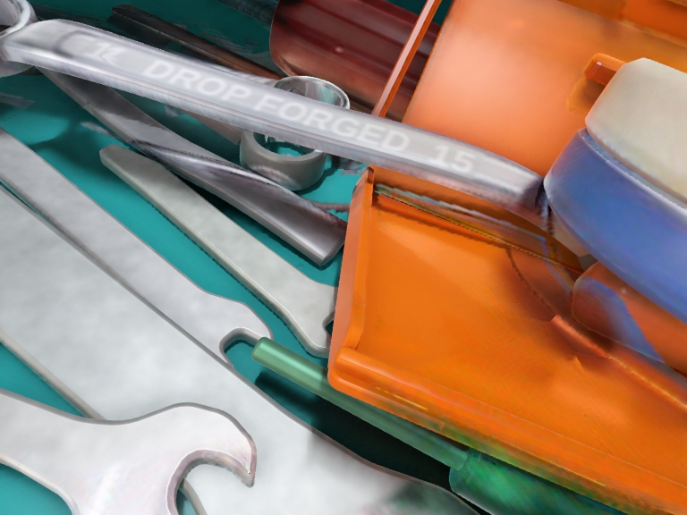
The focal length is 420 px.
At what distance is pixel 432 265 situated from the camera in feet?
0.262

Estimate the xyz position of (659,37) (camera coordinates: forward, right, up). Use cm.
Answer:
(10.4, 7.8, 5.4)

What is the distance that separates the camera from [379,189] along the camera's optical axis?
0.101 meters

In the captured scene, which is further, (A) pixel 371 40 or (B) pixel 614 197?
(A) pixel 371 40

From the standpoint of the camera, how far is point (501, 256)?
9.2cm

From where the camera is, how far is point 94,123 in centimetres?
12.0

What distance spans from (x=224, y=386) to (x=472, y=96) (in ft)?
0.296

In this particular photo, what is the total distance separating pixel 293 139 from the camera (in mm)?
85

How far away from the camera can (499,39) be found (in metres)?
0.108

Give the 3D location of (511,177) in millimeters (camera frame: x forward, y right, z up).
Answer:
(86, 34, 16)

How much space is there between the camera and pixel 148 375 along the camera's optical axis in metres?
0.074

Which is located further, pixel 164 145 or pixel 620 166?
pixel 164 145

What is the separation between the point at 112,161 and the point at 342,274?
2.93 inches

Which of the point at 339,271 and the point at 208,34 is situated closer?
the point at 339,271

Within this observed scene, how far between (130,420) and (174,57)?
0.070 meters

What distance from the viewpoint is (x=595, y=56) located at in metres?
0.098

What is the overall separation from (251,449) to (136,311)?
0.035 metres
